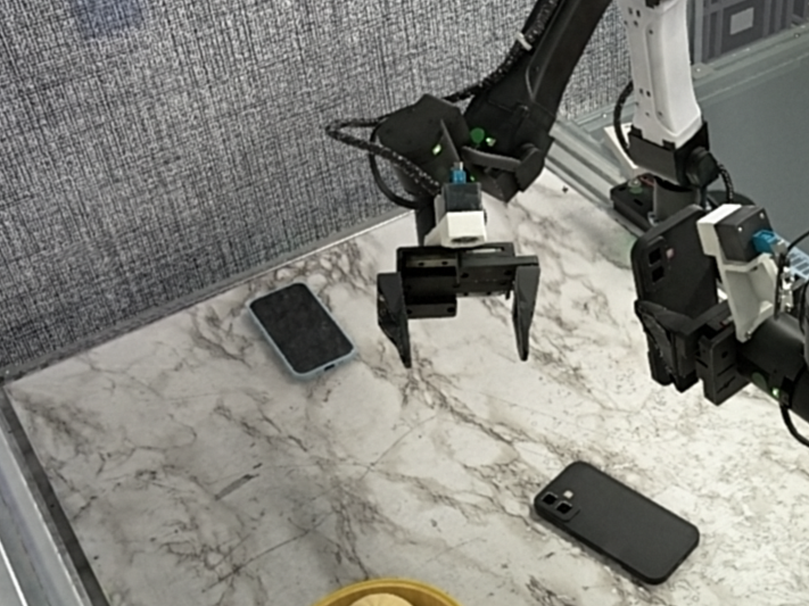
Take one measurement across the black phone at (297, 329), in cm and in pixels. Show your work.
Physical span ≈ 7.2 cm
Opposite edges: (275, 345), (325, 310)
Span in the image = √((325 - 275)² + (345 - 310)²) = 61 px
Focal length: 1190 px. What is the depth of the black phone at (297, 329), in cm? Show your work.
Distance from the camera = focal length × physical span / span in the image = 1190 × 7.2 / 61 = 140.5 cm
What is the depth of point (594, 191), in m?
1.524
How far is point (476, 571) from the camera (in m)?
1.068
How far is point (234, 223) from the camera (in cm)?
144.7
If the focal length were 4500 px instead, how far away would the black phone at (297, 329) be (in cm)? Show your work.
Distance from the camera = focal length × physical span / span in the image = 4500 × 7.2 / 61 = 531.1 cm
